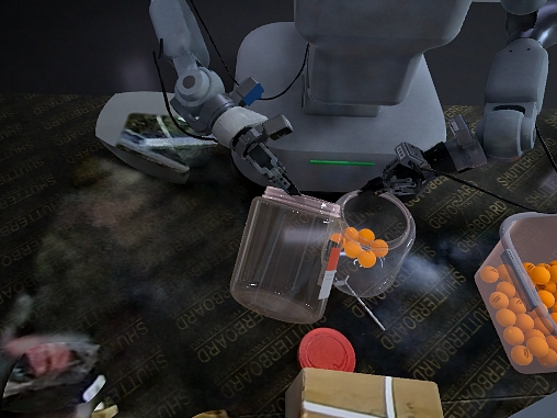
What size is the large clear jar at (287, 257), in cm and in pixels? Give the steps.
Real size ≈ 20.8 cm
Edge pixels: (272, 317), (304, 195)
Size in the image = √((304 − 272)² + (317 − 195)²) = 126 px
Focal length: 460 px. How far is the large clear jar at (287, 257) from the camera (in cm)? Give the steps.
Depth = focal length × real size / size in the image = 460 × 20.8 / 126 = 75.9 cm
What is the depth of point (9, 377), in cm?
98.3
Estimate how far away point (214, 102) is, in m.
0.833
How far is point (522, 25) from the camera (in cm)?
102.5
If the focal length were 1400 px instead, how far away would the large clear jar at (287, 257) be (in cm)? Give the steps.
Depth = focal length × real size / size in the image = 1400 × 20.8 / 126 = 231.1 cm
